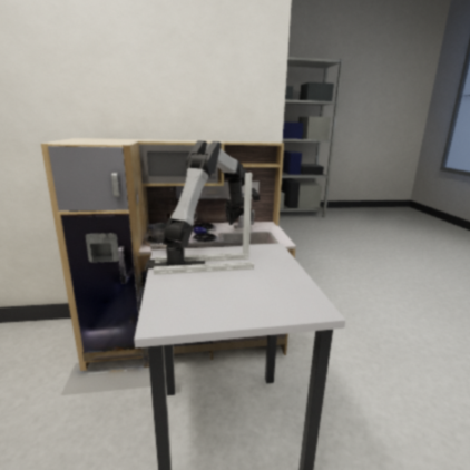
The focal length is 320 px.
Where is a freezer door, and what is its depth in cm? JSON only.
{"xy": [85, 178], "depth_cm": 122.0}
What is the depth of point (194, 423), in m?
1.266
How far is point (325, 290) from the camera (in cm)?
231.2
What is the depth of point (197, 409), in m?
1.330
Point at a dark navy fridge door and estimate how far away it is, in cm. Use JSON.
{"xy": [104, 243], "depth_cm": 136.6}
